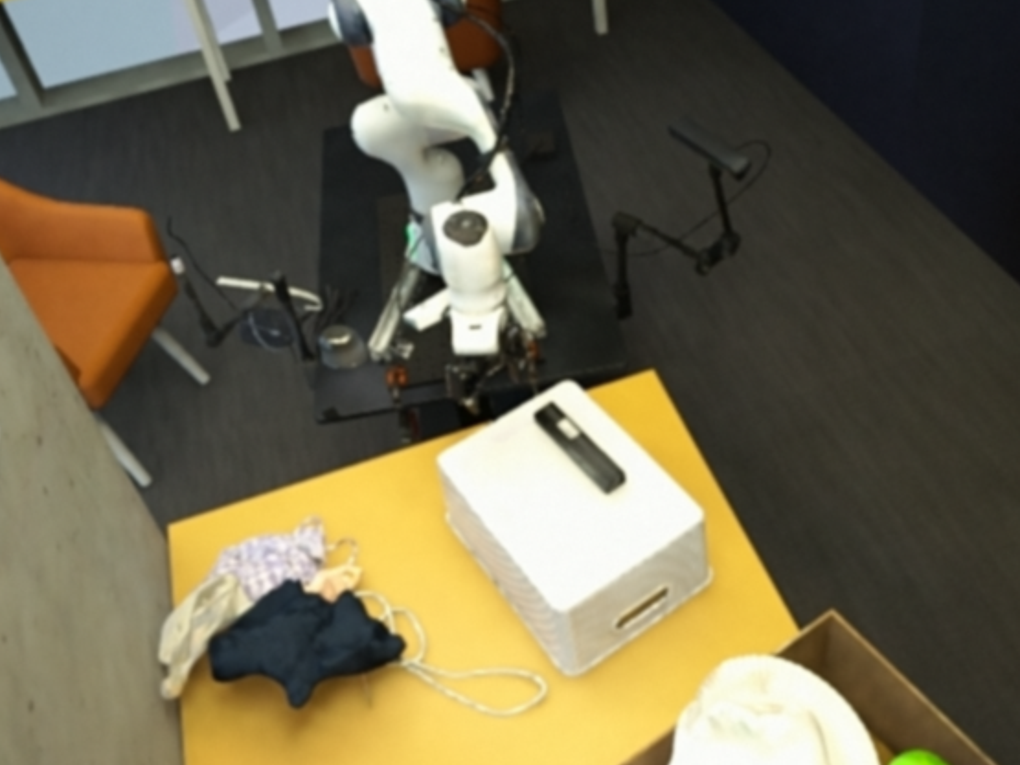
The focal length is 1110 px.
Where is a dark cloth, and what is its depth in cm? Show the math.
Pixel: (326, 648)
Edge pixels: (216, 682), (365, 607)
Apparent size = sqrt((365 - 216)**2 + (682 - 607)**2) = 167 px
Actual size ~ 23.3 cm
Depth = focal length * actual size / apparent size = 1110 * 23.3 / 167 = 154.9 cm
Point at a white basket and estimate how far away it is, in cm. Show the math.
Pixel: (565, 572)
Edge pixels: (500, 417), (656, 622)
Apparent size = sqrt((656 - 500)**2 + (622 - 417)**2) = 258 px
Actual size ~ 40.5 cm
Depth = focal length * actual size / apparent size = 1110 * 40.5 / 258 = 174.2 cm
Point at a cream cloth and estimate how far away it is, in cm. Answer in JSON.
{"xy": [214, 596], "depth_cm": 166.5}
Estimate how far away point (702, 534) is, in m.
1.66
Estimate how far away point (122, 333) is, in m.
2.79
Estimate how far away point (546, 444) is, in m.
1.79
